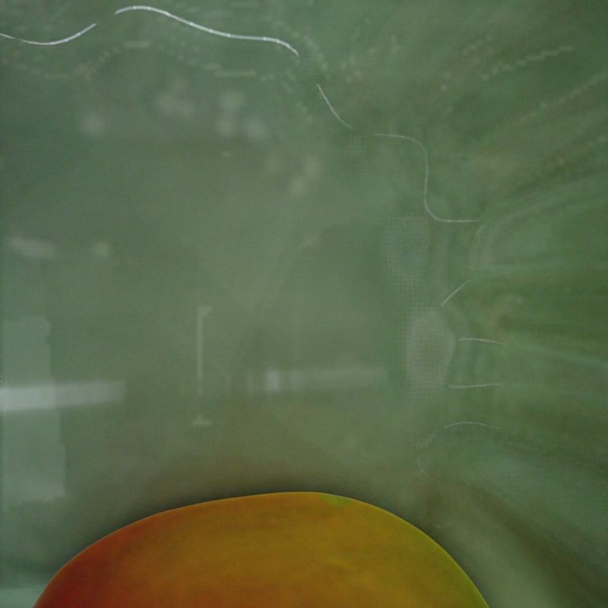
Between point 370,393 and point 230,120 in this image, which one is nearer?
point 230,120

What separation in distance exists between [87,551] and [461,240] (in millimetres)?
85

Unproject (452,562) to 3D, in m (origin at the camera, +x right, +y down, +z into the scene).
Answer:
(0.026, 0.046, 0.090)

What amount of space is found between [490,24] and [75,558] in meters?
0.10

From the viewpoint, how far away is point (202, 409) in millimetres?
96

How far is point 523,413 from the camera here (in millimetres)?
103

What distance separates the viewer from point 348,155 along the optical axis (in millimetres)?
87

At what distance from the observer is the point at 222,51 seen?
0.08m

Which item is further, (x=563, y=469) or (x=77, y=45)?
(x=563, y=469)

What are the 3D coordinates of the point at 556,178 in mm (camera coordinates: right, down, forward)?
(41, -21, 83)

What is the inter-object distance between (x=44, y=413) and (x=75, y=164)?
0.145 ft

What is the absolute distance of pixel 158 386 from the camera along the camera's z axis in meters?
0.09

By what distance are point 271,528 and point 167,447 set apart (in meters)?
0.03

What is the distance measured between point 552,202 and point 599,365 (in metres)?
0.03

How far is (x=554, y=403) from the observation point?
3.88 inches

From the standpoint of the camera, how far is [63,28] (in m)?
0.07

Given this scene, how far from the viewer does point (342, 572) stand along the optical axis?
0.262 feet

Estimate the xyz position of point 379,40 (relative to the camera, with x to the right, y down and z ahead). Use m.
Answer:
(0.011, -0.038, 0.073)

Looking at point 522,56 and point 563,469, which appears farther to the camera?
point 563,469

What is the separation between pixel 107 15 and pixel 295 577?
0.09 meters

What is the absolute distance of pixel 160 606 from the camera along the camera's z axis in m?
0.07
